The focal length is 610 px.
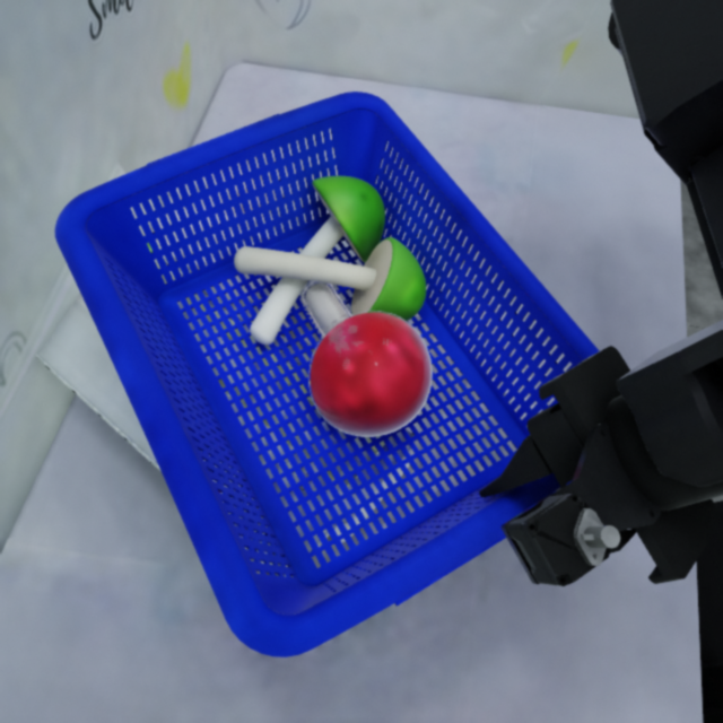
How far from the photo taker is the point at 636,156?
0.78 metres

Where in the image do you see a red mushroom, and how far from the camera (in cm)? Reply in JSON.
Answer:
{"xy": [365, 350], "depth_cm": 40.1}

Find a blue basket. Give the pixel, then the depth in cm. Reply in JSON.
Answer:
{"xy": [316, 600], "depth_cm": 32.9}

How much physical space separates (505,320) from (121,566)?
1.259ft

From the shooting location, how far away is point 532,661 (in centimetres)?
49.7

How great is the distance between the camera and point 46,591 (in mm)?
517

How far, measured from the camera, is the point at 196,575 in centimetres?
52.5

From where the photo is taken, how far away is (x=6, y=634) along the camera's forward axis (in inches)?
19.70

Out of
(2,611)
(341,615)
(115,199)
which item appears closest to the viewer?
(341,615)

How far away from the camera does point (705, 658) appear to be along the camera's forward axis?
0.94 metres

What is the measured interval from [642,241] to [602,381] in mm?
490

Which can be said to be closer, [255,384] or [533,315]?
[533,315]

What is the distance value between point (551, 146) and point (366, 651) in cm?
63.9

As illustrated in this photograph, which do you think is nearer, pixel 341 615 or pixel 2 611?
pixel 341 615

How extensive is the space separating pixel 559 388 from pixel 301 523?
0.22m

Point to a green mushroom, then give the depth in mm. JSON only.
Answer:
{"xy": [365, 231], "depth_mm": 478}

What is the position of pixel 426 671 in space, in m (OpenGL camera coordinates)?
(0.052, -0.250, -0.492)

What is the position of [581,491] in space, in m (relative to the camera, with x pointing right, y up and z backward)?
(0.089, -0.053, -0.248)

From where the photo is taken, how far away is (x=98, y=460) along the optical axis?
57.4cm

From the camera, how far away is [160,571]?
20.73 inches
